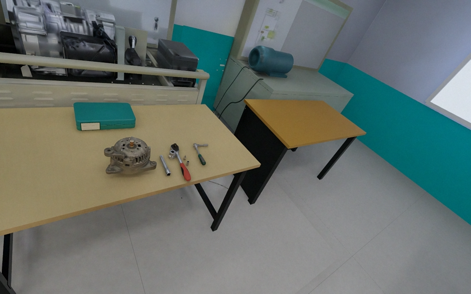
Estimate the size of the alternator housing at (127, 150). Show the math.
Physical size ≈ 12.7 cm
Edges: (120, 164), (135, 137)
Apparent size = √((135 - 120)² + (164 - 137)²) = 31 px
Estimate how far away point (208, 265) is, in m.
1.447
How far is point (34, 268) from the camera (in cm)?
114.9
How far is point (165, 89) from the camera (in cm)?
137.3
